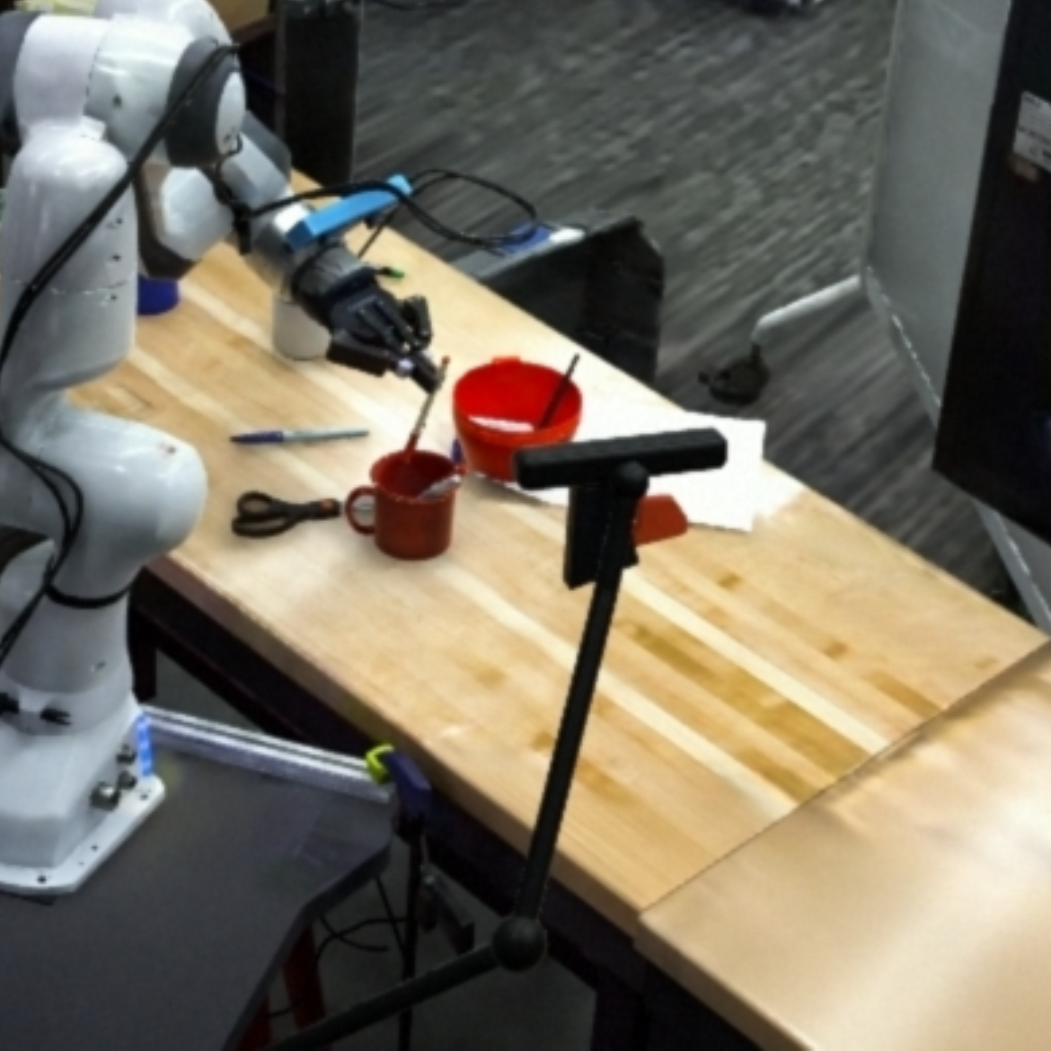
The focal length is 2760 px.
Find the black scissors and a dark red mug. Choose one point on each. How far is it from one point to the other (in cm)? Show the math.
Black scissors: at (322, 510), depth ≈ 278.5 cm
Dark red mug: at (424, 518), depth ≈ 272.8 cm
Difference across the image ≈ 11.2 cm
Depth difference = 278.5 - 272.8 = 5.7 cm
Straight-line distance = sqrt(difference across the image^2 + depth difference^2) = sqrt(11.2^2 + 5.7^2) = 12.6 cm
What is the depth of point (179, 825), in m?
2.463
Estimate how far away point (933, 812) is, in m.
2.544
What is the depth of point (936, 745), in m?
2.625
